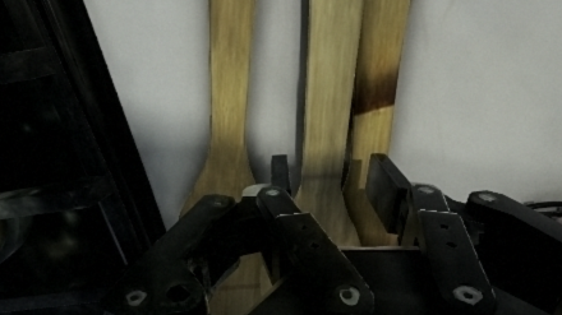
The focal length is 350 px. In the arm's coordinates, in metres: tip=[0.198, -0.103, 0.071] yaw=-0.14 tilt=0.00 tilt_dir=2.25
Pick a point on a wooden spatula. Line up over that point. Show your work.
Wooden spatula: pixel (336, 56)
Going straight down, the gripper lands at: (322, 165)
Offset right in the image ≈ 0.002 m
Offset up in the image ≈ 0.051 m
Image right, in the arm's axes = (cos(yaw), sin(yaw)) = (cos(-0.14), sin(-0.14)) = (0.990, -0.140)
Image up, in the arm's axes = (-sin(yaw), cos(yaw)) = (0.140, 0.990)
Move = offset right * image right + offset up * image up = 0.002 * (0.990, -0.140) + 0.051 * (0.140, 0.990) = (0.009, 0.050) m
Target = tip + move = (0.198, -0.103) + (0.009, 0.050) = (0.207, -0.053) m
Length of the move = sqrt(0.009^2 + 0.050^2) = 0.051 m
Lined up before moving (within 0.02 m)? 0.051 >= 0.02, so no
